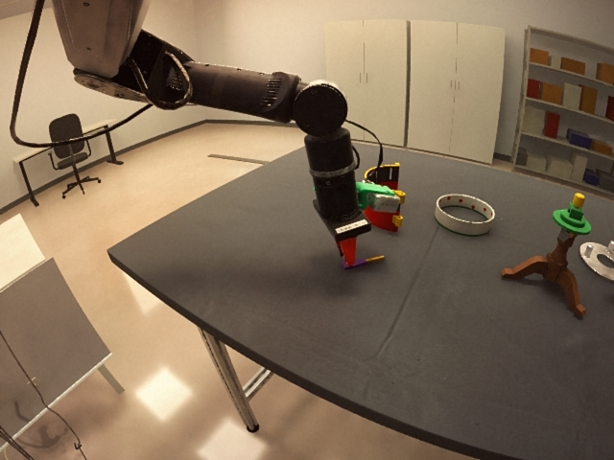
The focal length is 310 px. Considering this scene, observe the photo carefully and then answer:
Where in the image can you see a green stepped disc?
[563, 218]

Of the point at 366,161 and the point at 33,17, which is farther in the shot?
the point at 366,161

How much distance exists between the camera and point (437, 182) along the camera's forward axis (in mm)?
779

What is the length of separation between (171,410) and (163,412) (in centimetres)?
3.9

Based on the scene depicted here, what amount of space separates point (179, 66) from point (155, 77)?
3.9 cm

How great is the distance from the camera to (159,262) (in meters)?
0.531

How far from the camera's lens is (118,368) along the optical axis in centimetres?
129.7

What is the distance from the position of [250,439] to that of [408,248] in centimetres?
103.3

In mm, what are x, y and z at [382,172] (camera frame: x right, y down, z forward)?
(165, -125, 658)

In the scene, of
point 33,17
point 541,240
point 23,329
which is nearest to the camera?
point 33,17

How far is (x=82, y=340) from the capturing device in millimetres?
800

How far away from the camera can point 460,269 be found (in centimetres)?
47.1

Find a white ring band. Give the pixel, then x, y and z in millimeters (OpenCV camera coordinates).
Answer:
(461, 225), at (298, -8, 547)

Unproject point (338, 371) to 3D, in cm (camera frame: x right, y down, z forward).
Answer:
(3.6, 16.4, 33.3)

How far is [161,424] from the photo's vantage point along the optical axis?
41.86 inches

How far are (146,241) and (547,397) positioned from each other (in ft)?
2.400

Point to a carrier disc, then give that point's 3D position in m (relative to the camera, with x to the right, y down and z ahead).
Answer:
(597, 249), at (0.625, 0.042, 0.460)

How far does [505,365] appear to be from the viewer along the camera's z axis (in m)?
0.305

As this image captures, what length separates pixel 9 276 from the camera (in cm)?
69.0

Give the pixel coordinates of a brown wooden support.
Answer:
(566, 277)

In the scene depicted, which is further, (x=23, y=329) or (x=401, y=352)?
(x=23, y=329)
